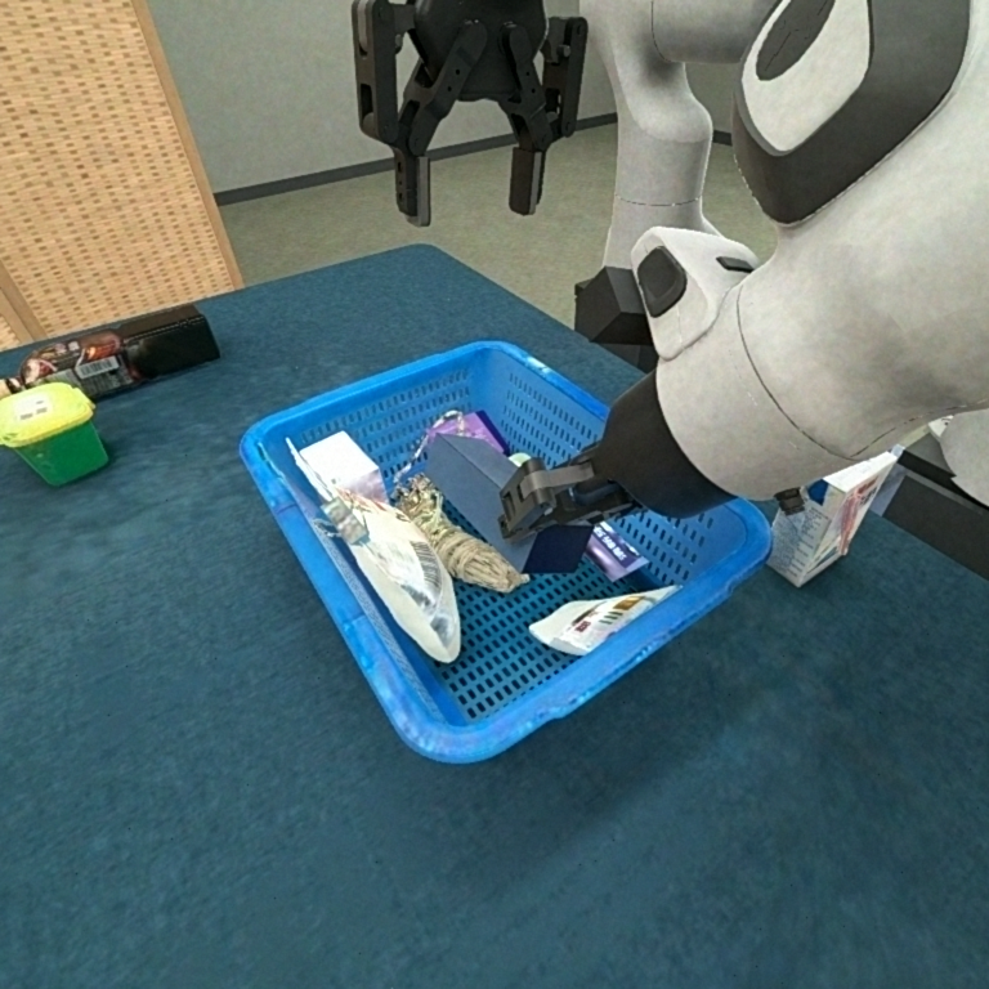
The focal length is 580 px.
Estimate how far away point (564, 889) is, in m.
0.326
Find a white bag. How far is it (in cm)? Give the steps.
Location: (415, 576)
Opposite edges: (378, 594), (436, 555)
Size in the image = √((436 − 378)² + (594 − 555)²) = 70 px
Actual size ≈ 4.9 cm
Depth = focal length × actual size / size in the image = 580 × 4.9 / 70 = 40.6 cm
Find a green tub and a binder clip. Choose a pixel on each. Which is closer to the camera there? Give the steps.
Green tub: at (31, 417), depth ≈ 57.3 cm
Binder clip: at (343, 522), depth ≈ 33.8 cm
Depths: 33.8 < 57.3
Closer: binder clip
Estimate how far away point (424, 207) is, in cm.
34.3
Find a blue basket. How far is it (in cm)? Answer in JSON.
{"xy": [277, 473], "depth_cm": 44.2}
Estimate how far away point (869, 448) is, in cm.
21.1
